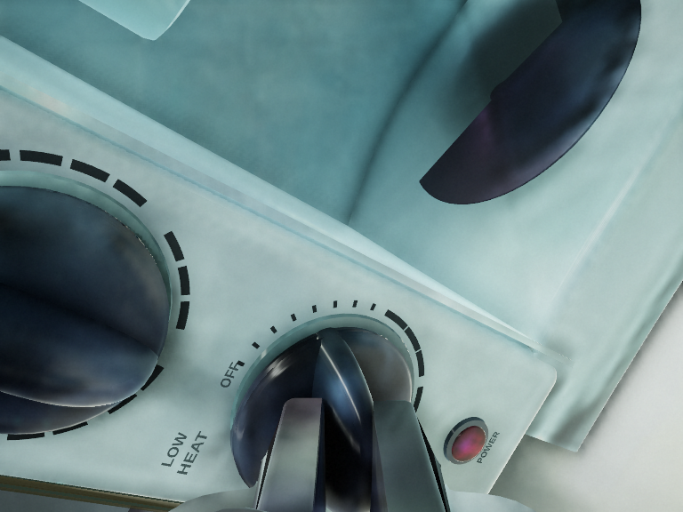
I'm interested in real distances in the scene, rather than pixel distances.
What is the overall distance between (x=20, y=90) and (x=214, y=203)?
0.096 ft

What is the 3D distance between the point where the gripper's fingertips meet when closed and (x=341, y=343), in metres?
0.020

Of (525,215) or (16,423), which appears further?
(525,215)

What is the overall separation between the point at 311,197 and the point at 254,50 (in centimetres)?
5.8

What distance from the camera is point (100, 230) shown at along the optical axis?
0.230 ft

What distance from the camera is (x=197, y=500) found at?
6.2 centimetres

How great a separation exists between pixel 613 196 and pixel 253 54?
0.132 meters

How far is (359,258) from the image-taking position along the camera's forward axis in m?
0.096

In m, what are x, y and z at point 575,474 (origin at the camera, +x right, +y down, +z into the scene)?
(0.067, 0.062, 0.146)

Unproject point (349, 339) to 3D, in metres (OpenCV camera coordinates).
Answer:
(0.001, 0.015, 0.093)

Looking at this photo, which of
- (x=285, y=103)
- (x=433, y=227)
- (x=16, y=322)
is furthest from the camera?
(x=285, y=103)

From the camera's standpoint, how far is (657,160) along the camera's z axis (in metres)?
0.119

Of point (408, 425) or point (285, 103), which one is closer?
point (408, 425)

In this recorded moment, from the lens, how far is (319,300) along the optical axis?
0.093 metres

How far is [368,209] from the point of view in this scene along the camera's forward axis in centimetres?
20.6

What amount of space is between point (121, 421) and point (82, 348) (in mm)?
25

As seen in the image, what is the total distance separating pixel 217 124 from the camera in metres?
0.184

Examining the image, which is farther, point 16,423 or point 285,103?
point 285,103

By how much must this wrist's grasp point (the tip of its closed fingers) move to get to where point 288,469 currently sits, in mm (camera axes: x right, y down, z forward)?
(-8, -9, -27)

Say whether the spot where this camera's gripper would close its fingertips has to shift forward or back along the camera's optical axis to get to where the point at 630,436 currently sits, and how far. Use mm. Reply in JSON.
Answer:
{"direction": "forward", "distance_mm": 48}

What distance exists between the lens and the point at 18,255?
0.066 meters

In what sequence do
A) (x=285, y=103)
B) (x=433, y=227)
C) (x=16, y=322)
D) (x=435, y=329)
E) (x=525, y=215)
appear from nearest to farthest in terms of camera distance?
1. (x=16, y=322)
2. (x=435, y=329)
3. (x=525, y=215)
4. (x=433, y=227)
5. (x=285, y=103)

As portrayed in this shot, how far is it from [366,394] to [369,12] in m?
0.165

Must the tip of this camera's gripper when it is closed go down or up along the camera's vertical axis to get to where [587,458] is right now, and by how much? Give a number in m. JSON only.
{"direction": "down", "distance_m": 0.022}

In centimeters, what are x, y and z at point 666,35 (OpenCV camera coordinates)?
(8.0, -5.4, 12.7)

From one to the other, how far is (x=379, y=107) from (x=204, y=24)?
0.076 metres

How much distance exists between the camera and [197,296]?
8.3cm
